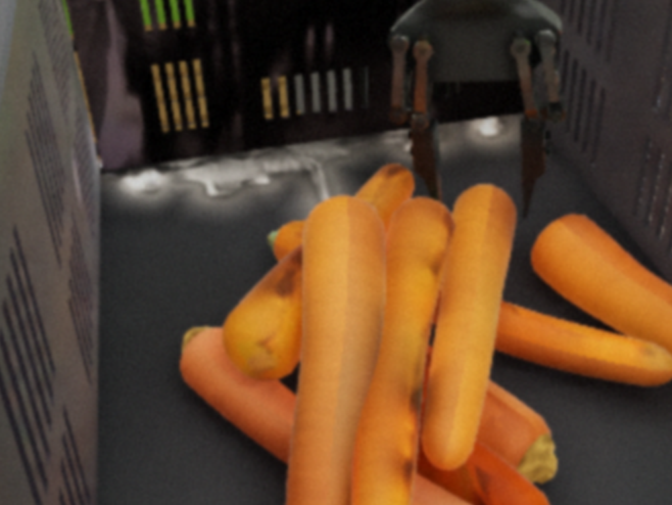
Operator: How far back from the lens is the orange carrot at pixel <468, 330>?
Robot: approx. 16.4in
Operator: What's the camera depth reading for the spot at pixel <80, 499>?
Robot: approx. 15.1in
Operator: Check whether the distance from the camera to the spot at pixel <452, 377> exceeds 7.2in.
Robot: yes
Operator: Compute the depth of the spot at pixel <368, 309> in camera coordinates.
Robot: approx. 15.9in
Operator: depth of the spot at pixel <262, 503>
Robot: approx. 16.6in
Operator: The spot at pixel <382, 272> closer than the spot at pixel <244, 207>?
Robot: yes
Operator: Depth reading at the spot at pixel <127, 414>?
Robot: approx. 18.2in
